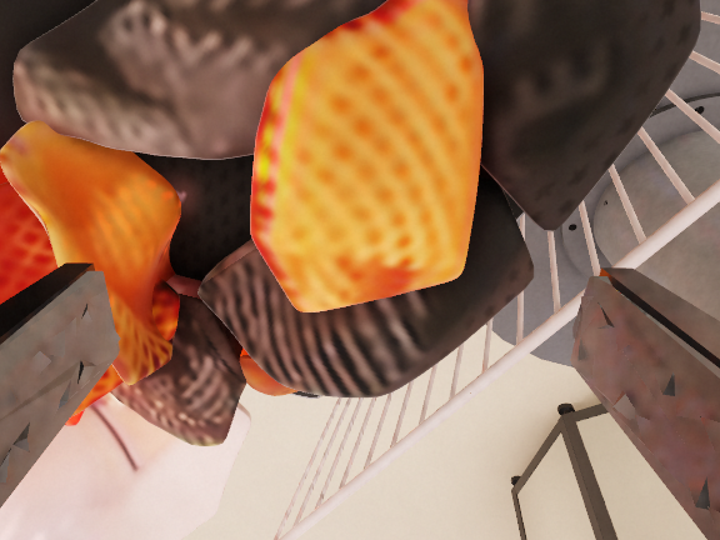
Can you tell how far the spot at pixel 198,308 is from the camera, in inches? About 8.4 in
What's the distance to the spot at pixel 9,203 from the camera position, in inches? About 6.8 in
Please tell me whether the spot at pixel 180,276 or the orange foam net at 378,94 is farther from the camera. The spot at pixel 180,276
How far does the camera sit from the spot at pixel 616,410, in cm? About 6.4 cm
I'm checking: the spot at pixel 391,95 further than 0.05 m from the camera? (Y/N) Y
